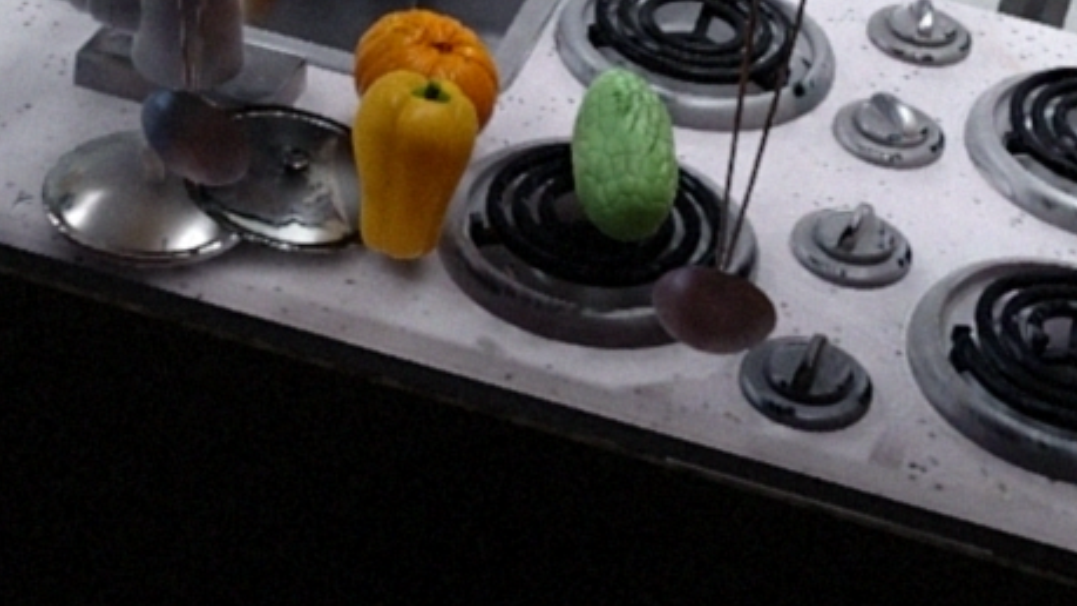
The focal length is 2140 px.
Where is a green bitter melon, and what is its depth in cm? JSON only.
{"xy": [627, 165], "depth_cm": 83.8}
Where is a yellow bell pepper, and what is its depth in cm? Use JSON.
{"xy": [435, 128], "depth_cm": 82.1}
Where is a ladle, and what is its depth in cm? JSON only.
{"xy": [728, 304], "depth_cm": 76.3}
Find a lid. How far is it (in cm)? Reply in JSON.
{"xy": [104, 184], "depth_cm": 84.4}
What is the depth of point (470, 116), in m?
0.833
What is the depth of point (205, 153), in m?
0.785
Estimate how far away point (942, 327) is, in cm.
86.7
